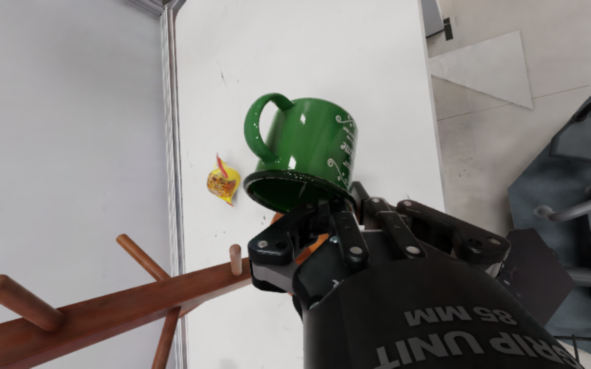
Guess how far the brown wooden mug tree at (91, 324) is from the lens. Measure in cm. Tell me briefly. I'd estimate 15.0 centimetres.
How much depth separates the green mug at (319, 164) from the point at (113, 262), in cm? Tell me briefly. That's about 50.7 centimetres.
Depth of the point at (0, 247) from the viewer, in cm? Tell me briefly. Approximately 51.9 centimetres.
